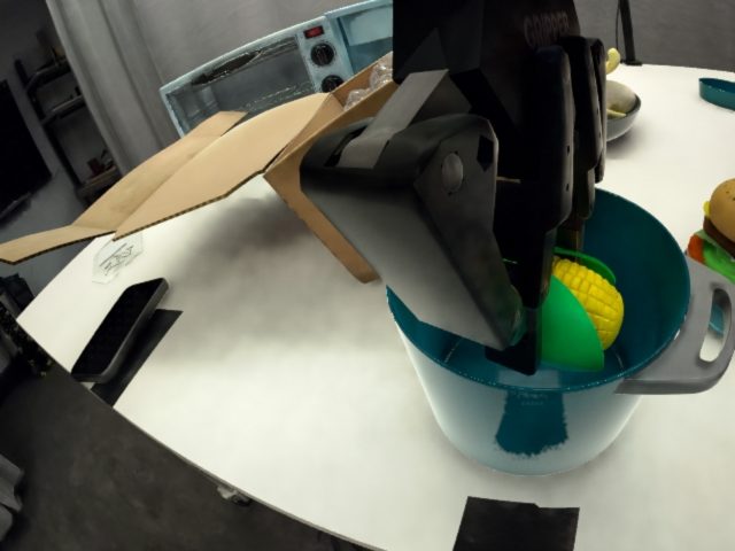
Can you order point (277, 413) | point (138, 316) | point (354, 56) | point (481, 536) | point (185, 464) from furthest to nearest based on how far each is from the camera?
point (185, 464) → point (354, 56) → point (138, 316) → point (277, 413) → point (481, 536)

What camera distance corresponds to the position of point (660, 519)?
3.74 inches

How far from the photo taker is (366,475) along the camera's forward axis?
0.523 ft

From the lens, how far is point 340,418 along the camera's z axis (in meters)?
0.189

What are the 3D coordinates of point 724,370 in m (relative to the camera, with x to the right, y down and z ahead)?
(0.095, 0.025, 0.064)

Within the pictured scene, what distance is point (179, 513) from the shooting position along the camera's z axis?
90.3 cm

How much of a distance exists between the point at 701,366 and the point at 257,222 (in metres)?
0.422

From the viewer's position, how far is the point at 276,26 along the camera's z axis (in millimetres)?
1233

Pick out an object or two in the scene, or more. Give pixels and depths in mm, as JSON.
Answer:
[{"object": "black phone", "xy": [118, 338], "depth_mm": 299}, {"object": "toy corn", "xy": [573, 325], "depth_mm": 108}]

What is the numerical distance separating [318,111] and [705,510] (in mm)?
407

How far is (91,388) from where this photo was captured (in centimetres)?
27.0

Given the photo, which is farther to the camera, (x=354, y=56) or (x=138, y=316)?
(x=354, y=56)

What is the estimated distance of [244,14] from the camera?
1198mm

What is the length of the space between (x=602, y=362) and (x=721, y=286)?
5.1cm

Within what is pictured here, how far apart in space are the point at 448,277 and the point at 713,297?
0.346 ft

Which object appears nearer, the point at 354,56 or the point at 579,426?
the point at 579,426

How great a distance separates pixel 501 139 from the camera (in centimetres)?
7.2

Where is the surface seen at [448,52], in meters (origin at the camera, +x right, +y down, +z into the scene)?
(0.014, -0.039, 0.056)
